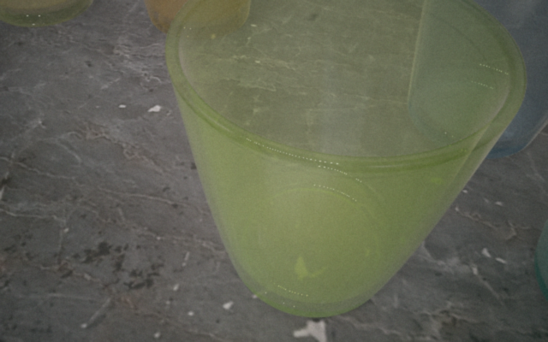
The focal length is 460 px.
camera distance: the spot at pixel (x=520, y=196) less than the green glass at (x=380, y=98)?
no

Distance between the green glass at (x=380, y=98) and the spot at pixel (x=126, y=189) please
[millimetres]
110 millimetres

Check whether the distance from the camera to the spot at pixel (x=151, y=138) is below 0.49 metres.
yes

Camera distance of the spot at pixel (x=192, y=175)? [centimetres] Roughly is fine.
20 centimetres

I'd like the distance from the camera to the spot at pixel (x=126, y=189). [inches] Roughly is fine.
8 inches

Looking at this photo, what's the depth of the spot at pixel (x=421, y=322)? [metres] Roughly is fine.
0.16 metres

